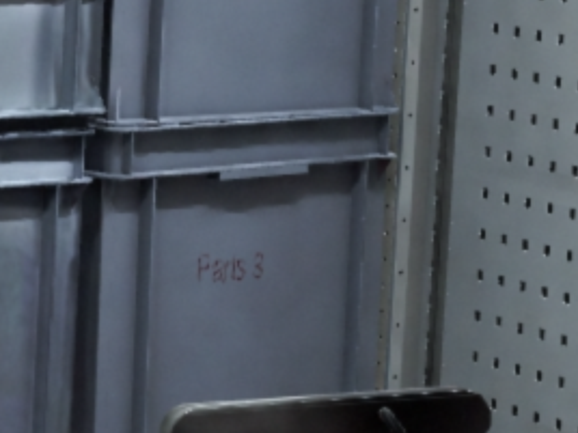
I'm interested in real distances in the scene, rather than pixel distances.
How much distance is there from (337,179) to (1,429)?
46.8cm

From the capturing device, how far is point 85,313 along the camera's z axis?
4.08 m

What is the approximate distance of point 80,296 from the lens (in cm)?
407.8

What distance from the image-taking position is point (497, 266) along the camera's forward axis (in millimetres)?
4196

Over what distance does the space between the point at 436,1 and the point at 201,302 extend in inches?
15.47

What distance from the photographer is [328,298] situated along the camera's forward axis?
4.29 metres

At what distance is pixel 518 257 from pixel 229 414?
5.766ft

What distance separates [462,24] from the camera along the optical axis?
4250 mm

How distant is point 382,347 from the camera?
4.36 m

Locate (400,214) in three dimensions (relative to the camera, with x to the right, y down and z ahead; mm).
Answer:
(105, -2, 4341)

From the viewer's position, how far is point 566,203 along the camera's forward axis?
409.0cm

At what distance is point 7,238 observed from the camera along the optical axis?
13.006 ft

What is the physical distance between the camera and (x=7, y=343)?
13.055ft

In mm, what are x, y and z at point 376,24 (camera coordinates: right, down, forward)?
(81, -178, 4270)

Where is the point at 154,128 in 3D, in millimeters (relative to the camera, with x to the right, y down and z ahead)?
(-119, -78, 4053)
